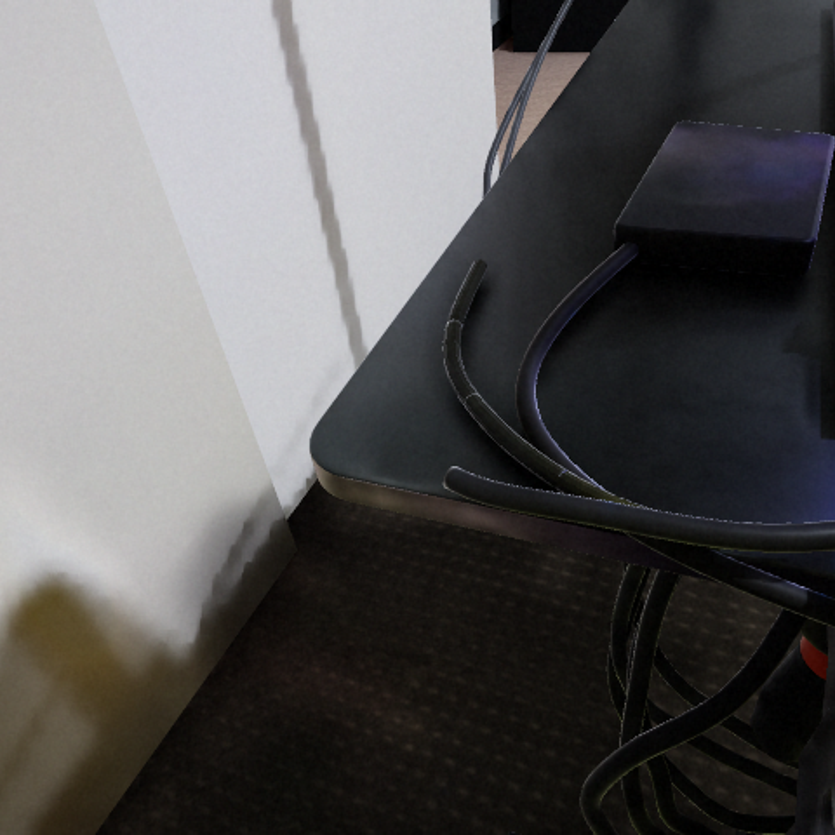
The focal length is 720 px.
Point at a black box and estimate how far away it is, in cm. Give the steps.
Pixel: (736, 221)
Endpoints: (635, 189), (822, 206)
Span in pixels = √((822 - 635)² + (206 - 189)²) = 188 px
Real span ≈ 6.6 cm
Depth = focal length · real span / span in pixels = 720 · 6.6 / 188 = 25.3 cm
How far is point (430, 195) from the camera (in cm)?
144.6
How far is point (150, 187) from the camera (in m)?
0.730
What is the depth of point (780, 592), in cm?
15.8
